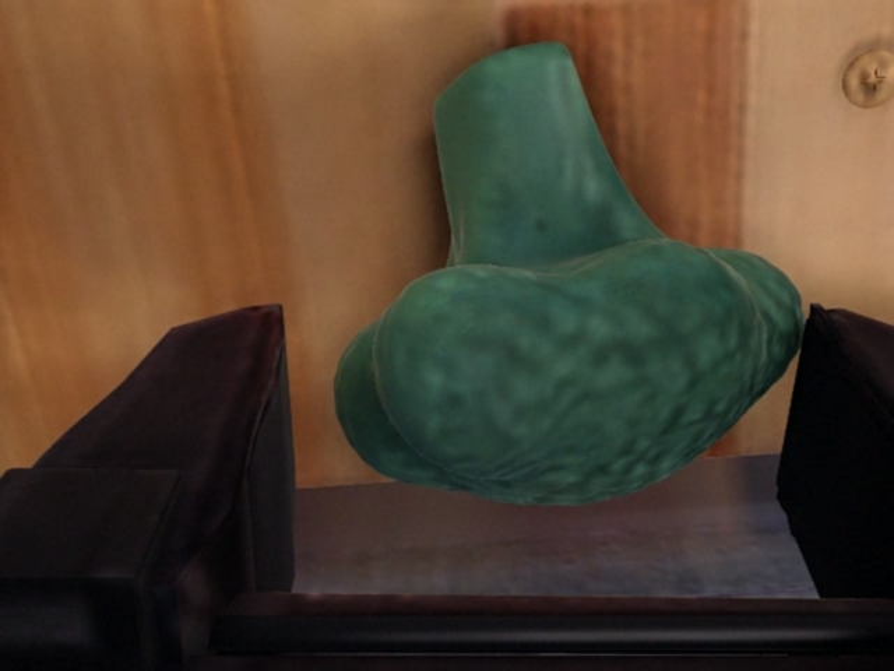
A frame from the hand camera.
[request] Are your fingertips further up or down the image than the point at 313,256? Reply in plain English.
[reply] The fingertips are further down in the image.
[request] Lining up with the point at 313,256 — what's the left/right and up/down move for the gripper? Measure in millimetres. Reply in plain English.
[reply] The offset is 29 millimetres to the left and 6 millimetres up.
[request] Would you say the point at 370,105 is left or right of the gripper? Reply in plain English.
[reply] That's left.
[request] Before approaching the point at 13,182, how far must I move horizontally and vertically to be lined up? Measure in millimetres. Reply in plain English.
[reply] 68 millimetres to the left and 16 millimetres up, roughly.
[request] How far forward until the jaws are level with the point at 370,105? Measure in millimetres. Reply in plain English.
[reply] Estimated 30 millimetres.
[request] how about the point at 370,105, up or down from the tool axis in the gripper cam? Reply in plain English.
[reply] Head up to aim at the point at 370,105.
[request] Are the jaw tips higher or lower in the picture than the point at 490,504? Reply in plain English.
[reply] The jaw tips are higher in the picture.
